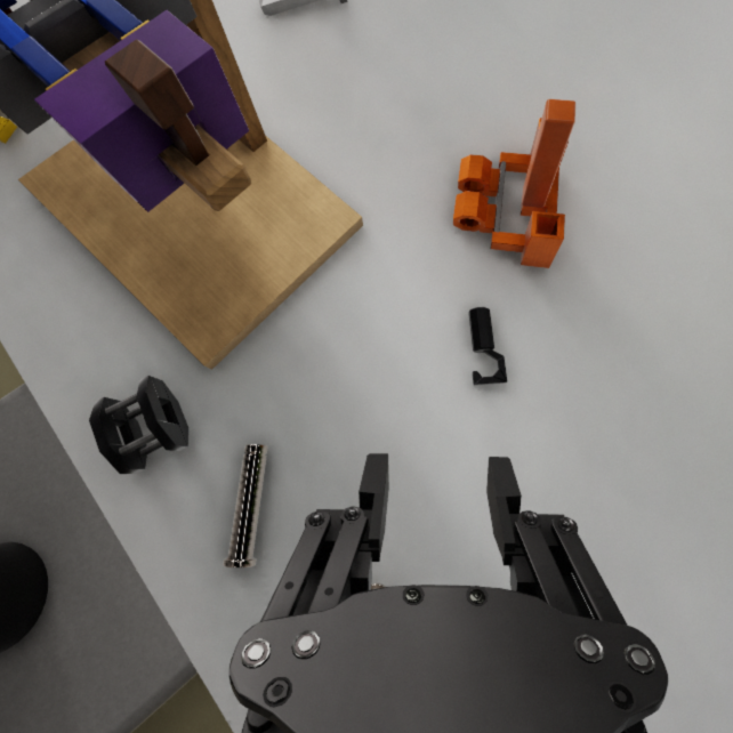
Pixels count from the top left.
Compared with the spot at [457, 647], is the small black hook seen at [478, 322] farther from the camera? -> Yep.
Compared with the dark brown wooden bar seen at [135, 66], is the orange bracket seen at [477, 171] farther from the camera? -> Yep.
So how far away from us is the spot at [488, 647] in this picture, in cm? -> 11.7 cm.
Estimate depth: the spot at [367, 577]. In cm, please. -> 14.4 cm.
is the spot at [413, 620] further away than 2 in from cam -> Yep.
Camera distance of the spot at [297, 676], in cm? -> 11.6 cm.
